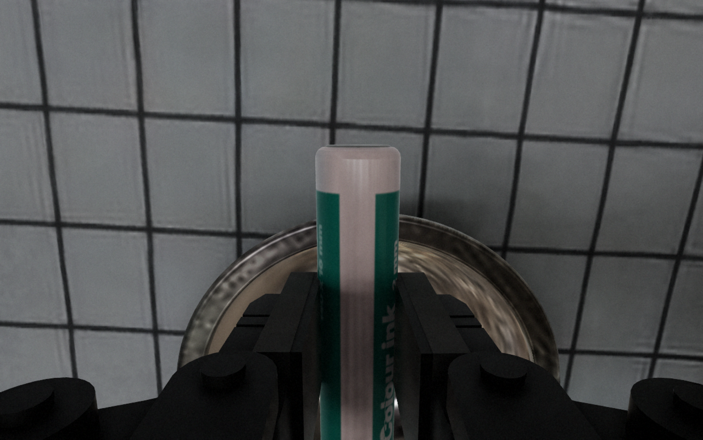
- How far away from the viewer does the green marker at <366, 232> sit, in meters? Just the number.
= 0.075
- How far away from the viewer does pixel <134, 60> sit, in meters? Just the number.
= 0.162
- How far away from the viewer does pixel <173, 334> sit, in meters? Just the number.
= 0.189
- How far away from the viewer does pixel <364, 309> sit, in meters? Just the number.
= 0.078
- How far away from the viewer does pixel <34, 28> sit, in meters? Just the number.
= 0.160
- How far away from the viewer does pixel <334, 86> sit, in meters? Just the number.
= 0.165
